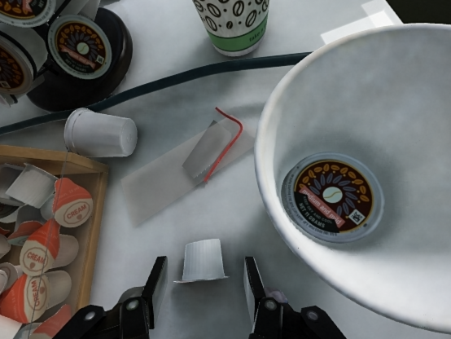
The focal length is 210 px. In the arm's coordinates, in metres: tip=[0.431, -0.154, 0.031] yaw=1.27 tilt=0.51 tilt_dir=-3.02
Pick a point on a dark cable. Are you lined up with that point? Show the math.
Dark cable: pixel (171, 79)
Going straight down, the gripper lands at: (210, 261)
Gap right in the picture ≈ -0.028 m
Gap up in the picture ≈ 0.151 m
Picture right, in the arm's axes = (cos(yaw), sin(yaw)) = (cos(1.27), sin(1.27)) = (0.296, 0.955)
Picture up, in the arm's axes = (-sin(yaw), cos(yaw)) = (-0.955, 0.296)
Move = gap right × picture right + gap up × picture up = -0.028 × (0.296, 0.955) + 0.151 × (-0.955, 0.296) = (-0.152, 0.018) m
New position = tip + move = (0.431, -0.154) + (-0.152, 0.018) = (0.279, -0.136) m
Length of the move = √((-0.152)² + 0.018²) = 0.153 m
Lined up (within 0.02 m)? 0.153 ≥ 0.02, so no
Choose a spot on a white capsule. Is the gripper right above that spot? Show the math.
White capsule: pixel (95, 138)
Going straight down, the gripper lands at: (210, 261)
Gap right in the picture ≈ -0.093 m
Gap up in the picture ≈ 0.099 m
Picture right, in the arm's axes = (cos(yaw), sin(yaw)) = (cos(1.27), sin(1.27)) = (0.296, 0.955)
Picture up, in the arm's axes = (-sin(yaw), cos(yaw)) = (-0.955, 0.296)
Move = gap right × picture right + gap up × picture up = -0.093 × (0.296, 0.955) + 0.099 × (-0.955, 0.296) = (-0.122, -0.060) m
New position = tip + move = (0.431, -0.154) + (-0.122, -0.060) = (0.309, -0.214) m
Length of the move = √((-0.122)² + (-0.060)²) = 0.136 m
Lined up (within 0.02 m)? 0.136 ≥ 0.02, so no
